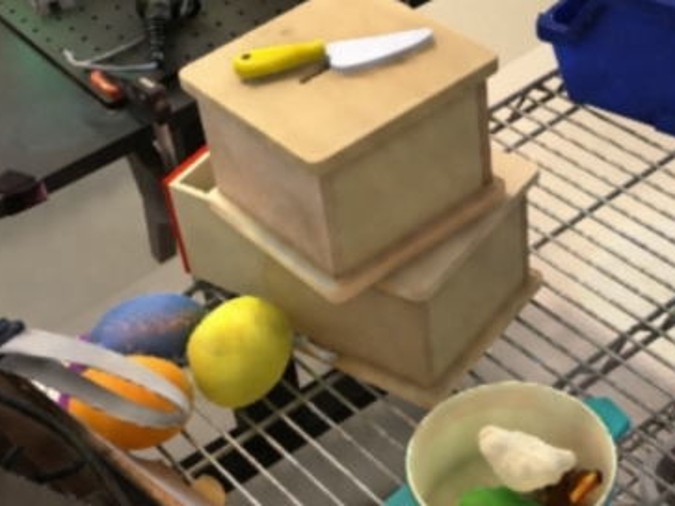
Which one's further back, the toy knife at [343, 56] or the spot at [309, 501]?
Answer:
spot at [309, 501]
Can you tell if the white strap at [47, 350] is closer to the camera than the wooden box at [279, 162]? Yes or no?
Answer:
yes
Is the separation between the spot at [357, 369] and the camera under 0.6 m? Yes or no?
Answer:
no
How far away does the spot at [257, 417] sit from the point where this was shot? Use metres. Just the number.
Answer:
1.715
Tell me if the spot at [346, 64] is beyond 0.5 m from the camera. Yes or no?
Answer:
yes
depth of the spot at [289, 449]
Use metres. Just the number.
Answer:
1.768
